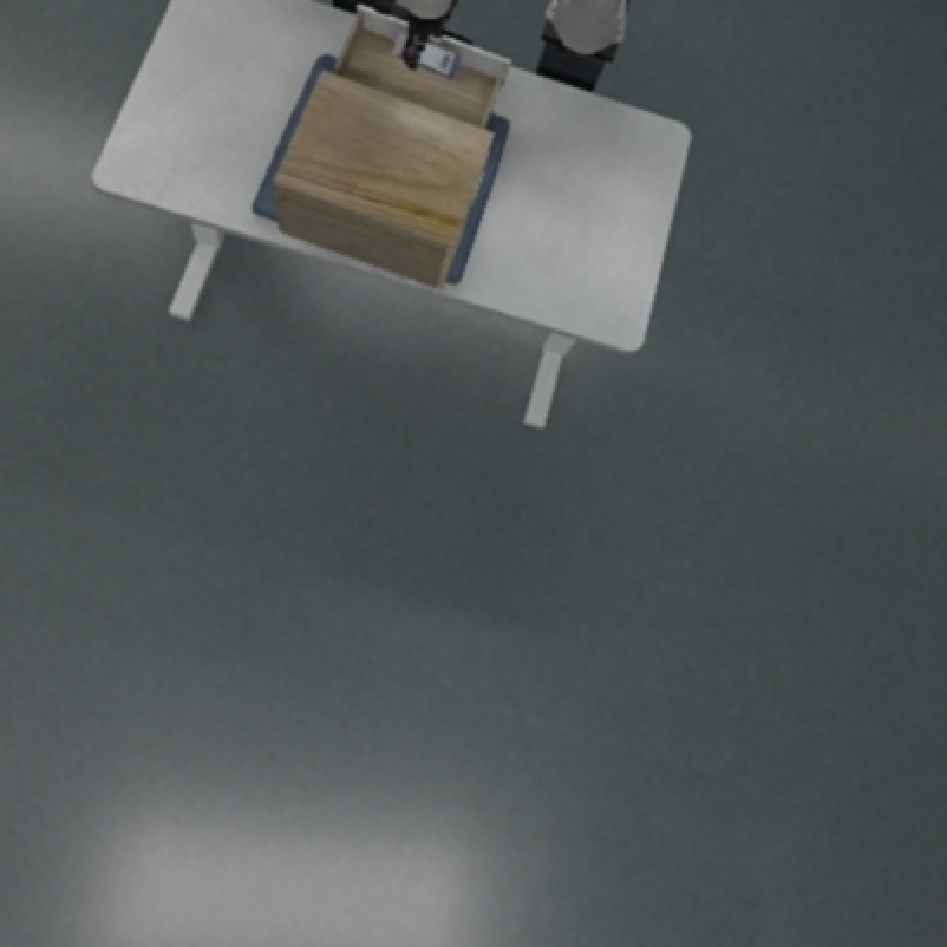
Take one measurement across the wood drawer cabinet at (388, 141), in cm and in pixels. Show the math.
Physical size ≈ 35.0 cm
Opposite edges: (303, 111), (483, 174)
Size in the image = √((483 - 303)² + (174 - 111)²) = 191 px
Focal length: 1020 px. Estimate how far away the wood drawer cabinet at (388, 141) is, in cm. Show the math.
Distance = focal length · physical size / size in the image = 1020 · 35.0 / 191 = 186.9 cm
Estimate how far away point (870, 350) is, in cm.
302.4
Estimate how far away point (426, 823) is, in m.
2.444
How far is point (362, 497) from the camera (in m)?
2.656
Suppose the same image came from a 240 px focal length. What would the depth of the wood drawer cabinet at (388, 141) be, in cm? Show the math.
Distance = focal length · physical size / size in the image = 240 · 35.0 / 191 = 44.0 cm
